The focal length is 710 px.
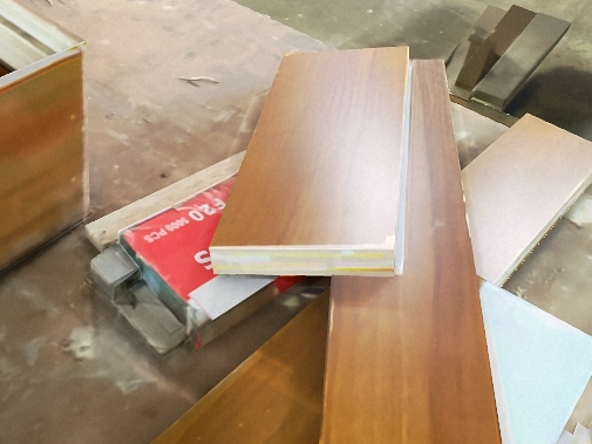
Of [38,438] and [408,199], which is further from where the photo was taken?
[408,199]

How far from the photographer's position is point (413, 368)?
0.952 ft

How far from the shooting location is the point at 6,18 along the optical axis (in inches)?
12.97

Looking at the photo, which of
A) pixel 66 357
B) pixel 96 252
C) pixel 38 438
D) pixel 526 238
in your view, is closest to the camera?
pixel 38 438

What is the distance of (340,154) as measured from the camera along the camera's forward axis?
398 mm

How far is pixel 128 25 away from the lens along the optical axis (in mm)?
559

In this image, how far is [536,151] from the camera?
47.5 cm

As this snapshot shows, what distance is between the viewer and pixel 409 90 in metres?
0.485

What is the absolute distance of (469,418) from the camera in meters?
0.269

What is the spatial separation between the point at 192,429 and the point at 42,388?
0.251 ft

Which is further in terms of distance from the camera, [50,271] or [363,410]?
[50,271]

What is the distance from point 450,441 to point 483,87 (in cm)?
157.7

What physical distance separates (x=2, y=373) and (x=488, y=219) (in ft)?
0.898

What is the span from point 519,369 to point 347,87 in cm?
22.2

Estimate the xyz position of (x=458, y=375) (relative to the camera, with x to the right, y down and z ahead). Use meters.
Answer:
(0.064, 0.060, 0.286)

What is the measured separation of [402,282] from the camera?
0.332 m

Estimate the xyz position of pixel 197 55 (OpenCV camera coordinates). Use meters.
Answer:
(-0.076, -0.129, 0.540)
